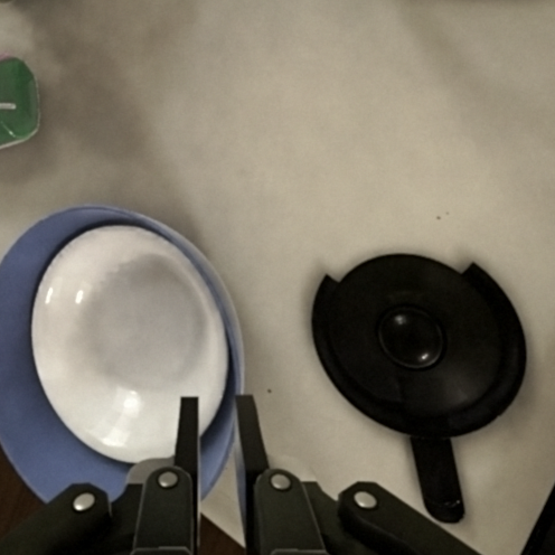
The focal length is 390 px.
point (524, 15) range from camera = 19.9cm
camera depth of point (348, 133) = 22.7cm
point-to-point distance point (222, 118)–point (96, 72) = 11.3cm
